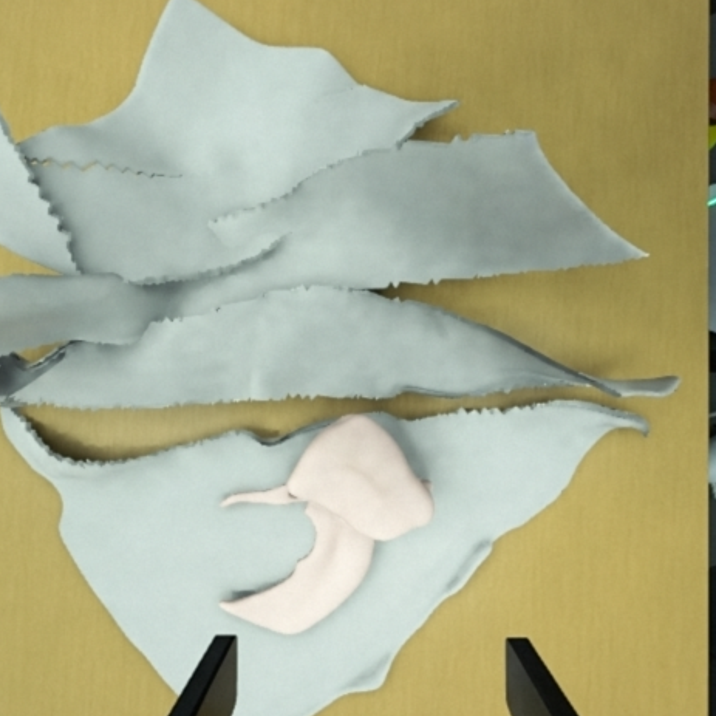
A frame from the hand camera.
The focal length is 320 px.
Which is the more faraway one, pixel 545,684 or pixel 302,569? pixel 302,569
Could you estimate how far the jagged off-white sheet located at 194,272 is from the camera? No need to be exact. roughly 22 cm
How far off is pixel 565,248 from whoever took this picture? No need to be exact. roughly 17 cm
